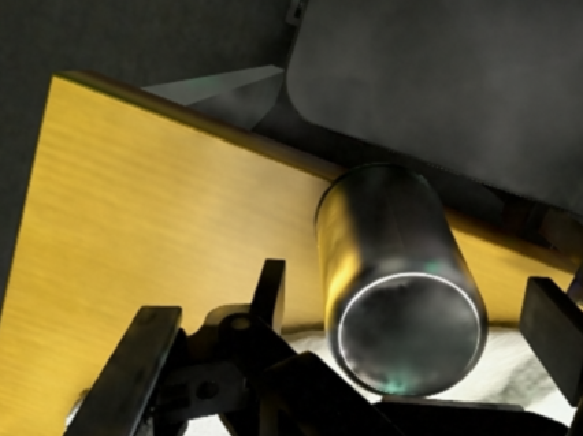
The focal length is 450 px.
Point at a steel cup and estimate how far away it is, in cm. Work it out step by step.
Location: (392, 220)
Endpoints: (323, 312), (461, 252)
Size in pixels = √((461 − 323)² + (312 − 252)²) = 150 px
Actual size ≈ 4.9 cm
Distance from the camera = focal length × actual size / size in pixels = 450 × 4.9 / 150 = 14.7 cm
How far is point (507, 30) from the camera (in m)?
0.197
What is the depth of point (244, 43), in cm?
91.1
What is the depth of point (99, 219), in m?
0.230
